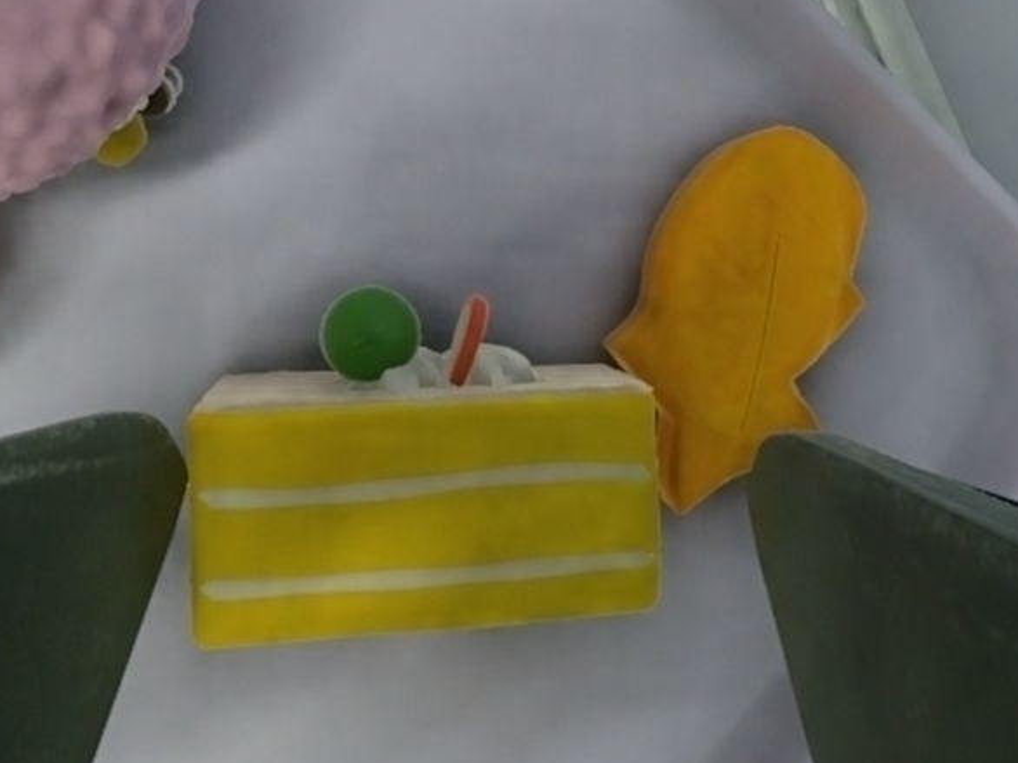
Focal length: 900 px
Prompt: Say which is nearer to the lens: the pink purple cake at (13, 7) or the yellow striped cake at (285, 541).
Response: the pink purple cake

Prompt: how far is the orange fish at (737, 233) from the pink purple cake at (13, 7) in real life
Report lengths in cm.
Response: 10.1 cm

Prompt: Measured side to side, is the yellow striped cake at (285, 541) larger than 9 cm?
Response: no

